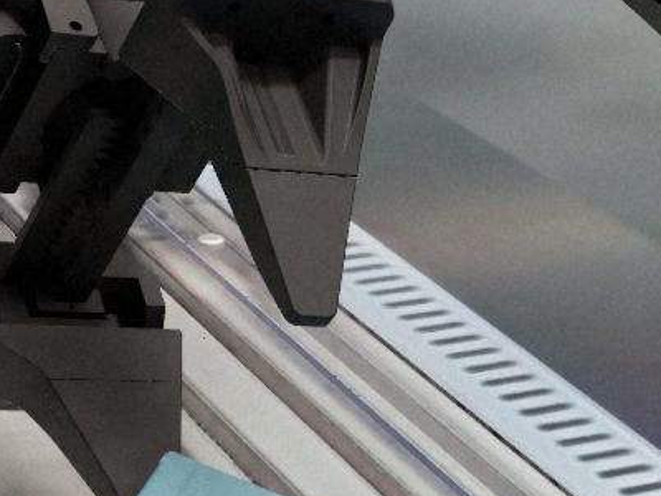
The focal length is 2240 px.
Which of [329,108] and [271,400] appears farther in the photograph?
[271,400]

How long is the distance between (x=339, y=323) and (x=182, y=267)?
69mm

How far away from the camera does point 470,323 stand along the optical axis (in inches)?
28.76

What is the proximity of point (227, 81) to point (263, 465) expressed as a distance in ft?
0.58

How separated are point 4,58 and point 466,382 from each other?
0.21 meters

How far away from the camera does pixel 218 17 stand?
49.0 cm

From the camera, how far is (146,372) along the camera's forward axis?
0.57m

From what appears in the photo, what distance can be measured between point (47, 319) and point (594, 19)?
572 millimetres

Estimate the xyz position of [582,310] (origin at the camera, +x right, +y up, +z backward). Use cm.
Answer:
(8.4, -2.1, -75.0)

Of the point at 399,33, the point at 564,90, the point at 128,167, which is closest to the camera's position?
the point at 128,167

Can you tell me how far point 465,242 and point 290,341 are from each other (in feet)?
0.39

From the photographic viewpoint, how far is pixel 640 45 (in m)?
1.06

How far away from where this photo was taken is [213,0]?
0.48 meters

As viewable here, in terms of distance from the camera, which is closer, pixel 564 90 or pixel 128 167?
pixel 128 167

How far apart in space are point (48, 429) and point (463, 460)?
0.15 metres

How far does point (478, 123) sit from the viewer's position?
0.94 metres

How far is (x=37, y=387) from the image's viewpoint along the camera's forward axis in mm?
561

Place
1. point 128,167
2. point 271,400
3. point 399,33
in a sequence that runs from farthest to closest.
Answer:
point 399,33, point 271,400, point 128,167

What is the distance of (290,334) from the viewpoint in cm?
71.7

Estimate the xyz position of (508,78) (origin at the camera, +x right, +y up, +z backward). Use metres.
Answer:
(0.079, 0.075, -0.997)

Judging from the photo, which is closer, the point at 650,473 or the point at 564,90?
the point at 650,473

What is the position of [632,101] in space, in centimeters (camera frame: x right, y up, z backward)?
(13.0, 6.3, -97.3)

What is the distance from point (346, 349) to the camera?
0.72 m
